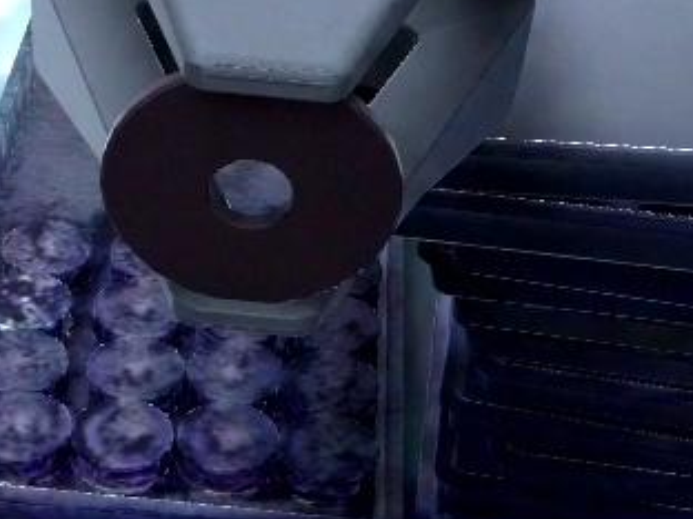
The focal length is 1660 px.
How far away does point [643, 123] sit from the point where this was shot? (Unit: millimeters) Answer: Around 373 millimeters.
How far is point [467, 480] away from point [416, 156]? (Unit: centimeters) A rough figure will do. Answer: I'd say 27 centimeters.
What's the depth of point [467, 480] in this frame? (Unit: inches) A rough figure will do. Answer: Close to 18 inches.
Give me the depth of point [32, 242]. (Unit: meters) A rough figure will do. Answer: Roughly 0.53 meters from the viewpoint.
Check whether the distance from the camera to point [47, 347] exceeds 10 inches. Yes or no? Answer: Yes.
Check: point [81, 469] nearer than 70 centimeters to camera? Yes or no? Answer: Yes.
